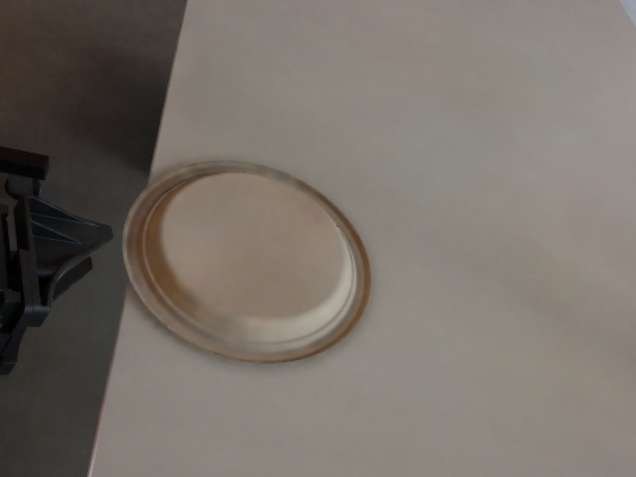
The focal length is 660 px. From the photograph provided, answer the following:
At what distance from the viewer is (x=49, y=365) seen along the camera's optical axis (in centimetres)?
125.3

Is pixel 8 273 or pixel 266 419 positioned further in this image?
pixel 266 419

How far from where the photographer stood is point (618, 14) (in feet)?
4.075

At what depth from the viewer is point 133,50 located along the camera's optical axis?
193.5 cm

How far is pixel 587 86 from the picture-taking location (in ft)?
3.345

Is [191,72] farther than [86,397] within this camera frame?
No

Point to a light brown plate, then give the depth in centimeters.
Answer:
(240, 296), 54.3 centimeters

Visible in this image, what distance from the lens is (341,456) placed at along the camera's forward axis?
0.505 meters

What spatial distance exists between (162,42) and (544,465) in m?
1.778

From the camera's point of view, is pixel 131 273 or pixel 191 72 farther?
pixel 191 72

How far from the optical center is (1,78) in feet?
5.568

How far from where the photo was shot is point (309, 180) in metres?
0.690

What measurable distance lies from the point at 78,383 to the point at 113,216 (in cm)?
43.1

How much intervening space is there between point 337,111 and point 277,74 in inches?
3.39

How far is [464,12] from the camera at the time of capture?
1.053m

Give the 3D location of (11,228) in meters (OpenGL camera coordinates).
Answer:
(-0.668, 0.022, -1.419)

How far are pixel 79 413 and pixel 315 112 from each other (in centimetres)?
78.5

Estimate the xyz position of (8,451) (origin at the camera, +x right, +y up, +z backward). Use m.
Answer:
(-0.538, -0.371, -1.133)
